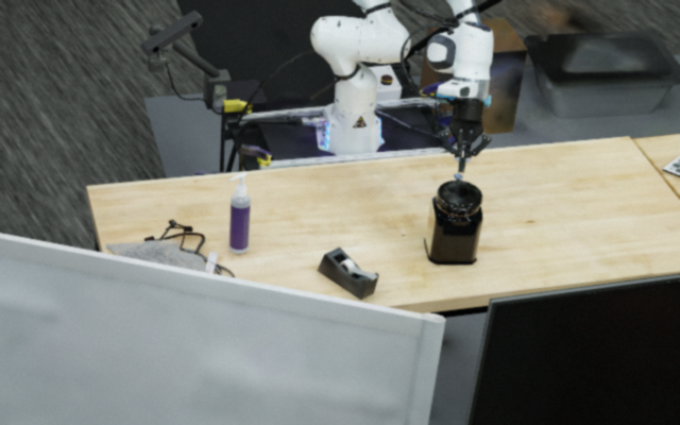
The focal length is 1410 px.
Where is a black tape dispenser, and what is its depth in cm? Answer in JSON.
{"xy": [363, 282], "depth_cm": 322.8}
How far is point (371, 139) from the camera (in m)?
3.797
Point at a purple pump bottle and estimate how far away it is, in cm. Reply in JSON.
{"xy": [239, 215], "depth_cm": 329.6}
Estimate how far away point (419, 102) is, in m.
4.030
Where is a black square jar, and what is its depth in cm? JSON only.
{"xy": [459, 205], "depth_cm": 329.8}
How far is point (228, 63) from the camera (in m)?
4.177
